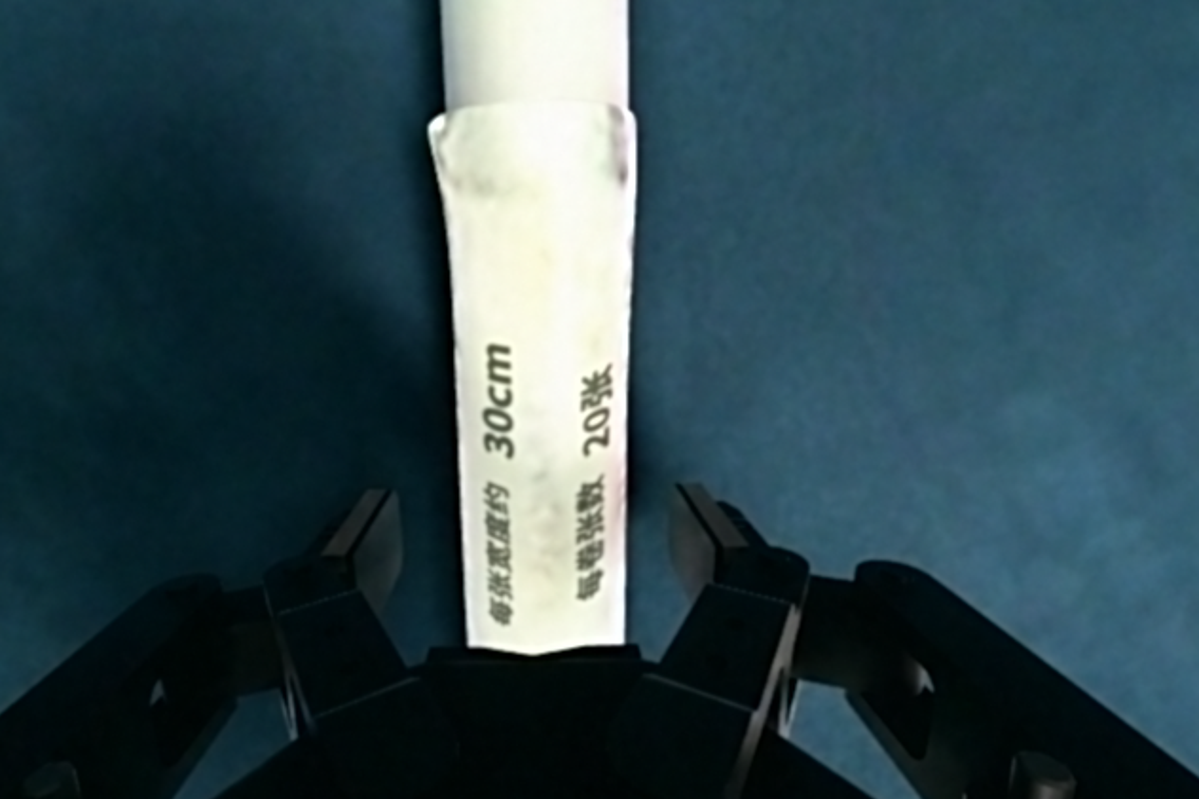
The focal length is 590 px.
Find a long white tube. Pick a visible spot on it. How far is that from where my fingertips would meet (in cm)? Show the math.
Where the fingertips would meet: at (534, 525), depth ≈ 15.4 cm
Long white tube: at (534, 467), depth ≈ 13.2 cm
Ahead = object depth - fingertip depth = 13.2 - 15.4 = -2.2 cm
Right of the fingertips ≈ -0.1 cm
Down from the fingertips ≈ -1.6 cm
Distance = √(ahead² + right² + down²) = √((-2.2)² + (-0.1)² + (-1.6)²) = 2.7 cm
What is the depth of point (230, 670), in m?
0.103
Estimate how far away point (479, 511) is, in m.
0.141
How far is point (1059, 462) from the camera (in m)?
0.167
